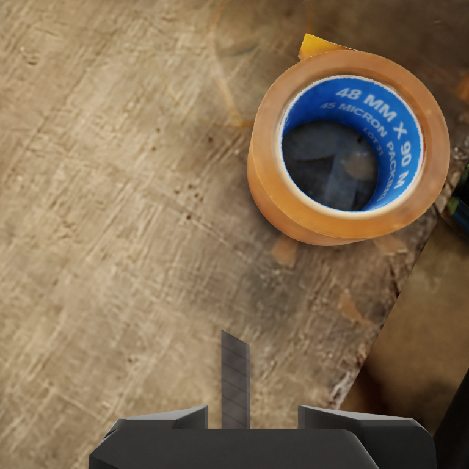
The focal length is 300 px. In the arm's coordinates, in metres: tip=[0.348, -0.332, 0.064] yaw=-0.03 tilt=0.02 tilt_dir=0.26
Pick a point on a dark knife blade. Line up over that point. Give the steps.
Dark knife blade: pixel (240, 352)
Where the gripper would land: (248, 390)
Gap right in the image ≈ -0.005 m
Gap up in the image ≈ 0.023 m
Image right, in the arm's axes = (cos(yaw), sin(yaw)) = (cos(-0.03), sin(-0.03)) = (1.000, -0.030)
Image up, in the arm's axes = (-sin(yaw), cos(yaw)) = (0.030, 1.000)
Move = gap right × image right + gap up × image up = -0.005 × (1.000, -0.030) + 0.023 × (0.030, 1.000) = (-0.004, 0.023) m
Target = tip + move = (0.348, -0.332) + (-0.004, 0.023) = (0.344, -0.309) m
Length of the move = √((-0.004)² + 0.023²) = 0.023 m
Lined up before moving (within 0.02 m)? 0.023 ≥ 0.02, so no
